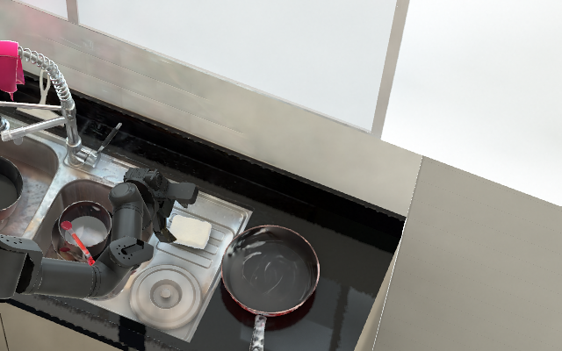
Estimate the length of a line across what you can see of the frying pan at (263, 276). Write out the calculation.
Real span ≈ 24.3 cm
Edge pixels: (232, 298), (319, 265)
Span in pixels = √((319 - 232)² + (298 - 265)²) = 93 px
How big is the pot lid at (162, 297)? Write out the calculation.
Real span ≈ 19.2 cm
Edge pixels: (129, 297), (202, 297)
Span in pixels = 202 - 129 = 73 px
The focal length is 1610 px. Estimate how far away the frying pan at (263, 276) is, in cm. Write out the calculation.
Distance = focal length × real span / span in pixels = 1610 × 24.3 / 93 = 420.7 cm
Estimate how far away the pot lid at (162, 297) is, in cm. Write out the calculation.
Distance = focal length × real span / span in pixels = 1610 × 19.2 / 73 = 423.5 cm
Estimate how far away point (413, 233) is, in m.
4.29
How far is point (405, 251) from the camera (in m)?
4.38
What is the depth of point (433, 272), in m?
4.42
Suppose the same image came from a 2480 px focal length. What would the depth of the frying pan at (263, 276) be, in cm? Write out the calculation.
Distance = focal length × real span / span in pixels = 2480 × 24.3 / 93 = 648.0 cm
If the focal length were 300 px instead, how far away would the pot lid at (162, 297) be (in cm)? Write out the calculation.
Distance = focal length × real span / span in pixels = 300 × 19.2 / 73 = 78.9 cm
